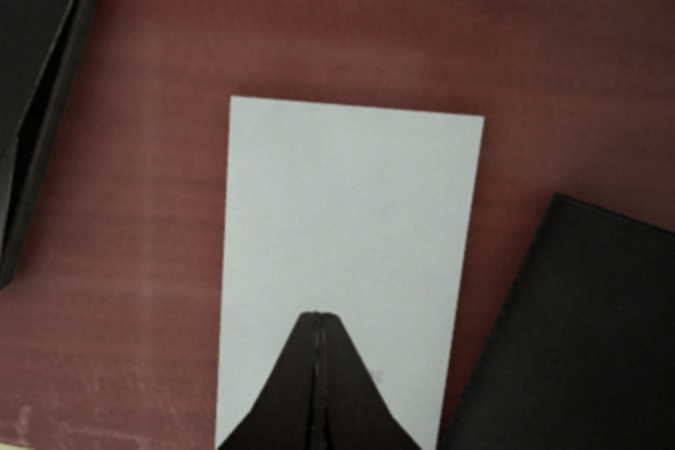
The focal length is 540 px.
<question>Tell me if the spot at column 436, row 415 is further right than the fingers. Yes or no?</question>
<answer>Yes.</answer>
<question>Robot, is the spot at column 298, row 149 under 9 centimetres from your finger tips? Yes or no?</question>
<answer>Yes.</answer>
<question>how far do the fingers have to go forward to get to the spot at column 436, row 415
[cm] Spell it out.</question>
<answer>Four centimetres.</answer>
